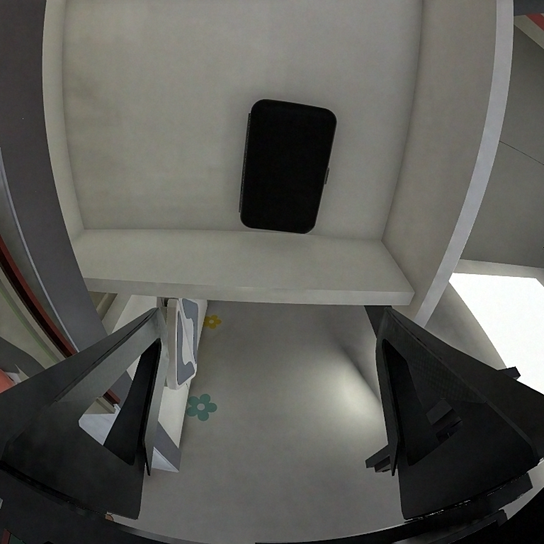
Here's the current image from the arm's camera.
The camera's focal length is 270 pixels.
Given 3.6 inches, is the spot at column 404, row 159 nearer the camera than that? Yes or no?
No.
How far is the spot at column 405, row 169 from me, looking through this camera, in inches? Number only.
7.9
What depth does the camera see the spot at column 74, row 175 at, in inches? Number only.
8.0
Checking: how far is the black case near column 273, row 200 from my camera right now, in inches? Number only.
8.3
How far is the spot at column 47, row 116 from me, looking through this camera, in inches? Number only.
5.8
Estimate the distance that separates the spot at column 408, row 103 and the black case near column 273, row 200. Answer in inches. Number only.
5.8
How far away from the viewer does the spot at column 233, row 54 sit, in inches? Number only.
6.2
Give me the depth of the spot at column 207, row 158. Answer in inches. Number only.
8.2
